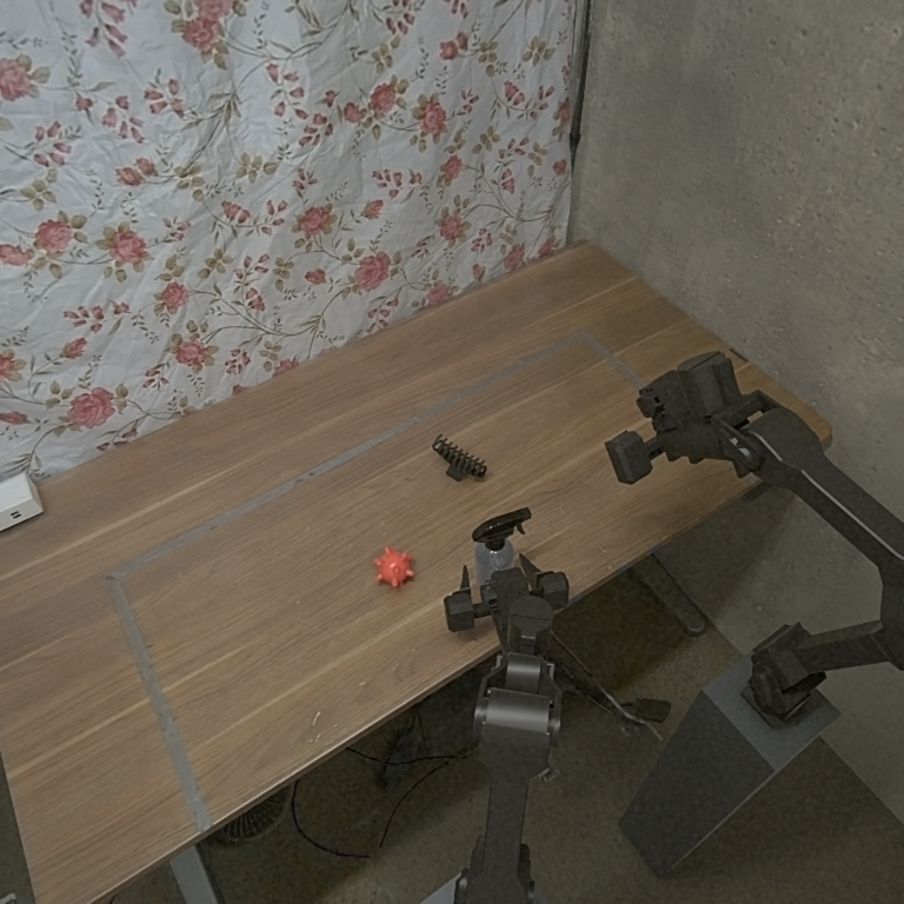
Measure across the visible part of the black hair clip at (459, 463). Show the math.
Physical span: about 10.8 cm
Edge pixels: (432, 447), (481, 477)
Apparent span = sqrt((481 - 432)^2 + (477 - 447)^2) = 57 px
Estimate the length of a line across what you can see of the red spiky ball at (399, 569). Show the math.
Physical span: about 7.2 cm
Edge pixels: (374, 559), (414, 575)
Apparent span = sqrt((414 - 374)^2 + (575 - 559)^2) = 43 px
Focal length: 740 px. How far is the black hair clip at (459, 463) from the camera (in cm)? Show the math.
Depth = focal length * physical span / apparent span = 740 * 10.8 / 57 = 140.2 cm
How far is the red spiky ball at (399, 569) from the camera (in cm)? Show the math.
Depth = focal length * physical span / apparent span = 740 * 7.2 / 43 = 123.9 cm
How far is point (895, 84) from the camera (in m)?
1.05
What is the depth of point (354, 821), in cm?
180.0
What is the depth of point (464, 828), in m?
1.78
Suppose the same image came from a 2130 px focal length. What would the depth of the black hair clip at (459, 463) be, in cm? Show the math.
Depth = focal length * physical span / apparent span = 2130 * 10.8 / 57 = 403.6 cm
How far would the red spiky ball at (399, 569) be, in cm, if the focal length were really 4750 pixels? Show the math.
Depth = focal length * physical span / apparent span = 4750 * 7.2 / 43 = 795.3 cm
